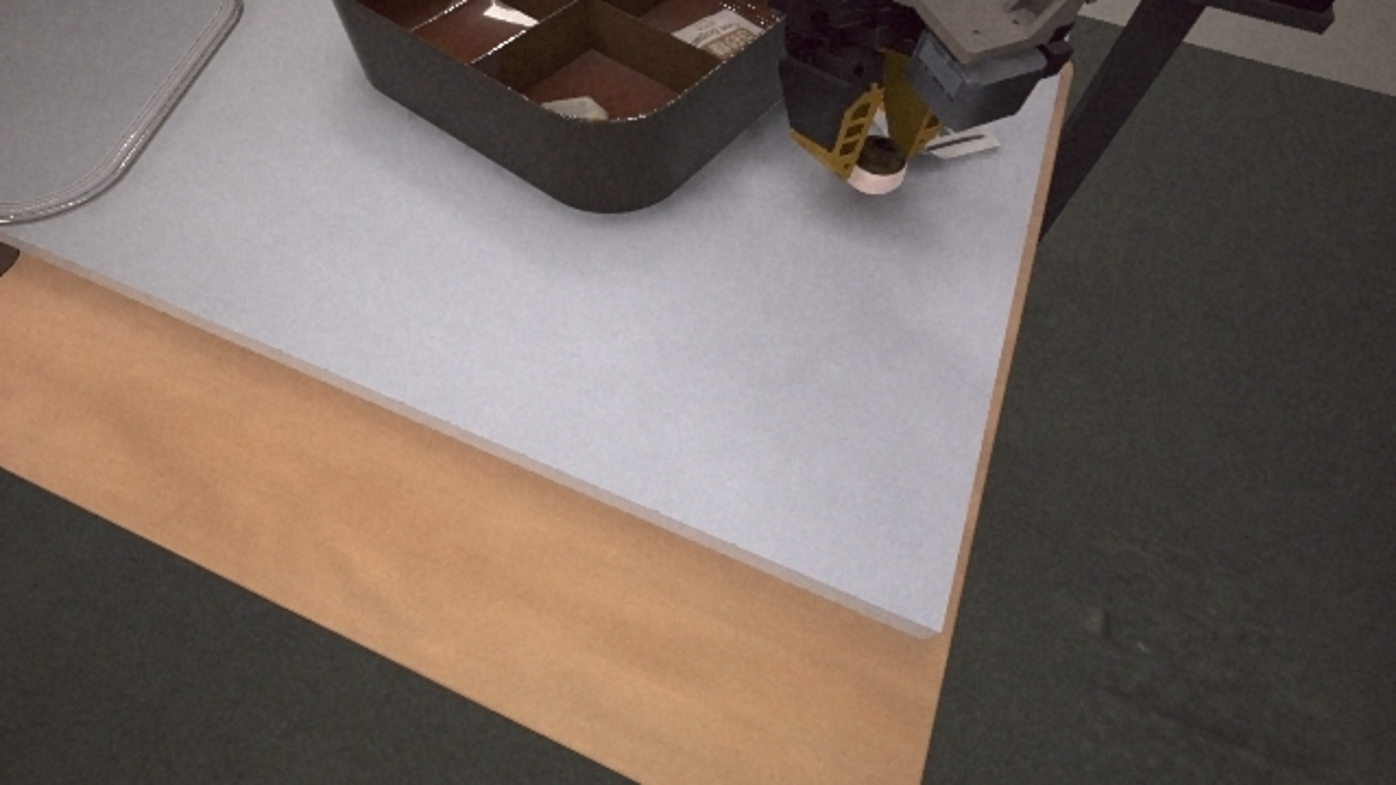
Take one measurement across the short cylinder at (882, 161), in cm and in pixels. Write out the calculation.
True size: about 3.6 cm
Edge pixels: (868, 193), (892, 139)
Size in the image = sqrt((892 - 868)^2 + (193 - 139)^2) = 59 px
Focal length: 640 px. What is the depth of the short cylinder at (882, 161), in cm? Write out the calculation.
Depth = focal length * true size / size in the image = 640 * 3.6 / 59 = 39.1 cm
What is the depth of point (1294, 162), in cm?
137.2
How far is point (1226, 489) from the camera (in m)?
0.96
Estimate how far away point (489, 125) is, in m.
0.36
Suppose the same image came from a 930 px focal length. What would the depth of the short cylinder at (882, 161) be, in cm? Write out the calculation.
Depth = focal length * true size / size in the image = 930 * 3.6 / 59 = 56.7 cm
